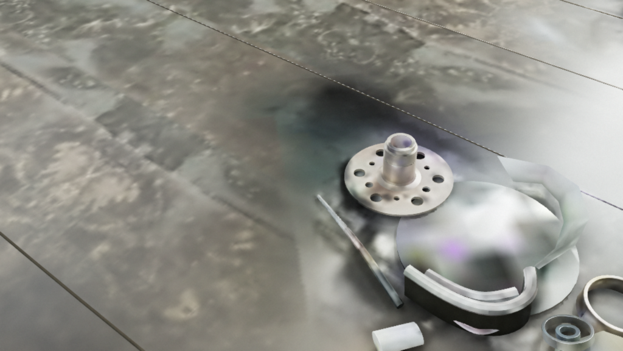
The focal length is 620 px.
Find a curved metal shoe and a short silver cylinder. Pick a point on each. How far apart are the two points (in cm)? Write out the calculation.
Curved metal shoe: at (504, 316), depth: about 44.7 cm
Short silver cylinder: at (400, 340), depth: about 44.0 cm
Difference across the image: about 7.7 cm
Depth difference = 44.7 - 44.0 = 0.7 cm
Distance = sqrt(difference across the image^2 + depth difference^2) = sqrt(7.7^2 + 0.7^2) = 7.7 cm
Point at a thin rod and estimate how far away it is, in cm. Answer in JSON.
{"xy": [389, 289], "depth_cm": 48.7}
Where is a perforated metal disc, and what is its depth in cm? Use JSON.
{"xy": [386, 181], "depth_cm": 57.3}
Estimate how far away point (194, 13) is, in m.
0.821
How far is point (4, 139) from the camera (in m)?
0.634
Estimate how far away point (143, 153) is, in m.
0.616
